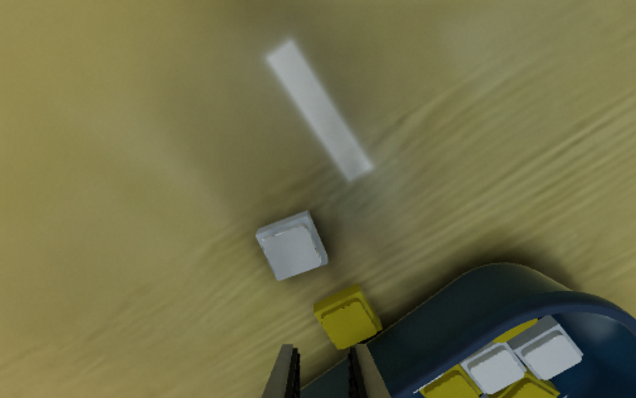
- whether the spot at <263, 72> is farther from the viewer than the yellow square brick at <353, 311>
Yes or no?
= no
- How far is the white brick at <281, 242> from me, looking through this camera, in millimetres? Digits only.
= 177
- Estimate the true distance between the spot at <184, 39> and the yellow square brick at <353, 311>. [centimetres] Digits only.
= 16.9
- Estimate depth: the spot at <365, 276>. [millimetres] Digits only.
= 201
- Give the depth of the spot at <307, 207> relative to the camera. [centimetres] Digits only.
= 18.7
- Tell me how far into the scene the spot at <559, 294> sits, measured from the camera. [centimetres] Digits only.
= 14.4
